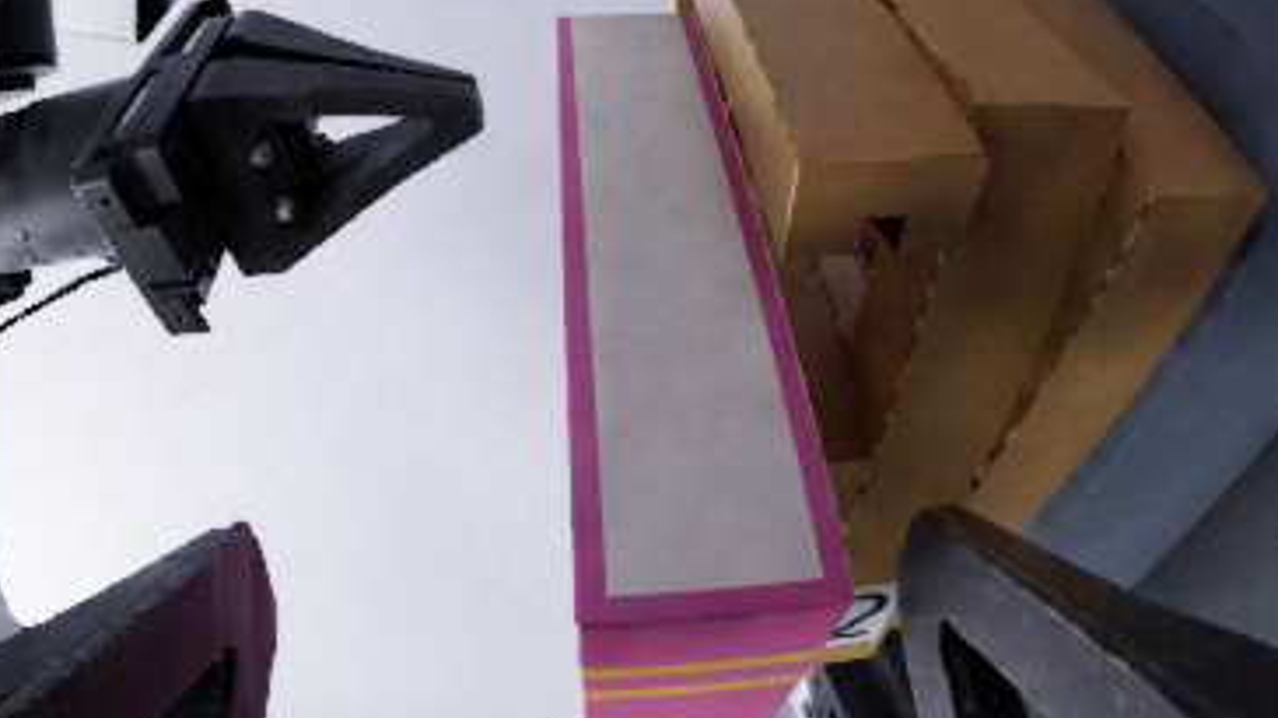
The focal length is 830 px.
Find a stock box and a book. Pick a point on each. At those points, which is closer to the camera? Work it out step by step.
Stock box: at (1237, 373), depth ≈ 11.2 cm
Book: at (730, 639), depth ≈ 7.2 cm
Depths: 7.2 < 11.2
Closer: book
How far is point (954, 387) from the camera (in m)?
0.120
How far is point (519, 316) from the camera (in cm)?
59.2
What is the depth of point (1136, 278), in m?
0.098
